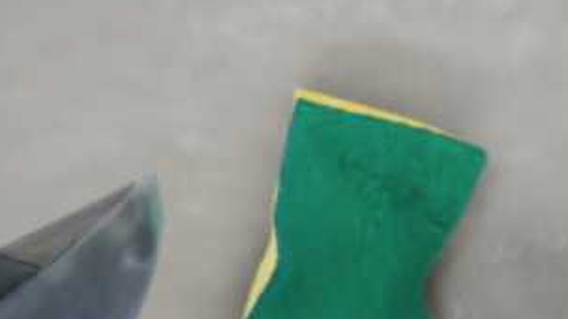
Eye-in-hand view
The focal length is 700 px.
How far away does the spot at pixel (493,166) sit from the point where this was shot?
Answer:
Approx. 26.0 cm.
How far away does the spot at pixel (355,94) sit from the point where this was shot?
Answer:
Approx. 24.8 cm.
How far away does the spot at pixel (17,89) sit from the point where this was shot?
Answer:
Approx. 22.7 cm.
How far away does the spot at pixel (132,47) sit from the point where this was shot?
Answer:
Approx. 23.3 cm.
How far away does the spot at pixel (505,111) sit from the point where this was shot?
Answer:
Approx. 26.0 cm.
